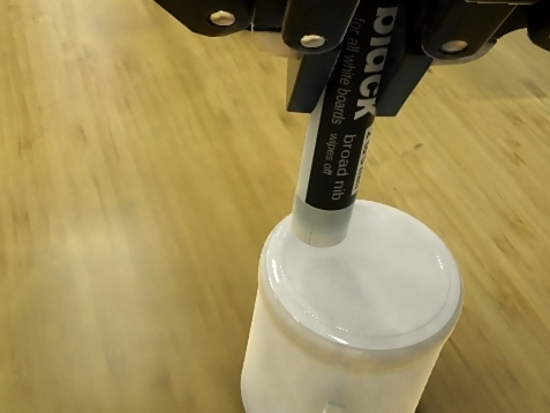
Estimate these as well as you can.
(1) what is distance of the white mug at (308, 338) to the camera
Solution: Depth: 18.9 cm.
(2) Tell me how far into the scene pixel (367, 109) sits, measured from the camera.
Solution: About 16.0 cm.
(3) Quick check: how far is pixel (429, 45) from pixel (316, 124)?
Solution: Looks like 4.5 cm.
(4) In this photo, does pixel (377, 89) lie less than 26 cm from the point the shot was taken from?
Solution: yes
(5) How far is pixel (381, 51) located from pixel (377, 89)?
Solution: Around 1.1 cm, point to point.
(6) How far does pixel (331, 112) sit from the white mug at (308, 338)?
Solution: 7.0 cm
